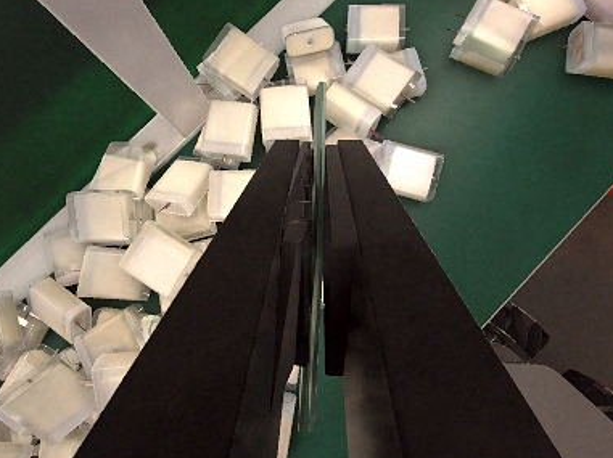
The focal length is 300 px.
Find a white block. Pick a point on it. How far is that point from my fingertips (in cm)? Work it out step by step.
Where the fingertips would meet: pixel (317, 191), depth: about 8.3 cm
White block: pixel (226, 114), depth: about 24.8 cm
Ahead = object depth - fingertip depth = 24.8 - 8.3 = 16.5 cm
Right of the fingertips: about -6.6 cm
Down from the fingertips: about -7.8 cm
Distance = sqrt(ahead^2 + right^2 + down^2) = sqrt(16.5^2 + (-6.6)^2 + (-7.8)^2) = 19.4 cm
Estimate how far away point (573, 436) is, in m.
0.599
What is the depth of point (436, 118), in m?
0.271
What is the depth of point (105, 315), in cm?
25.0
